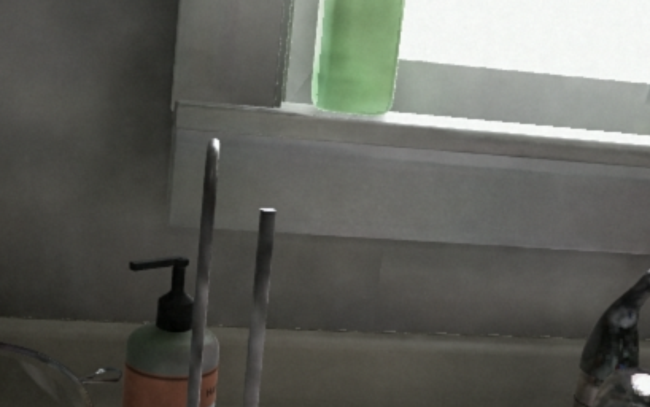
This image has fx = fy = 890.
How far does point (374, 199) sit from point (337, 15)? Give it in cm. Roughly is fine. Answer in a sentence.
The real-world distance between point (337, 15) and point (374, 199) is approximately 16 cm.
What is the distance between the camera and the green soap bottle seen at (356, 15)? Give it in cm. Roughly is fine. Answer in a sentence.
Measured from the camera, the green soap bottle seen at (356, 15) is 75 cm away.
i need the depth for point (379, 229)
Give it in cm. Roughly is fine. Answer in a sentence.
Relative to the camera, point (379, 229) sits at a depth of 78 cm.
